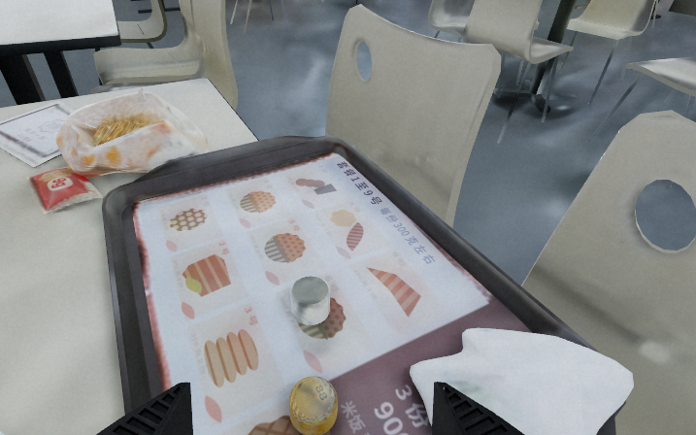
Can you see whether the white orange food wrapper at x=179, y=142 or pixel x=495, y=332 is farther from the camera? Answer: the white orange food wrapper at x=179, y=142
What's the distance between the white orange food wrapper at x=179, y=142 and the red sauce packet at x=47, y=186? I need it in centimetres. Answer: around 15.4 centimetres
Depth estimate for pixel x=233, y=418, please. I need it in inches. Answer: around 9.7 inches
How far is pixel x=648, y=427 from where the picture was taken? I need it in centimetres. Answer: around 47.9 centimetres
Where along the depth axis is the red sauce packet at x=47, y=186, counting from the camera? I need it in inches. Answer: around 16.3 inches
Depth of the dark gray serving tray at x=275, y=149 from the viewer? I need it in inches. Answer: around 18.8 inches
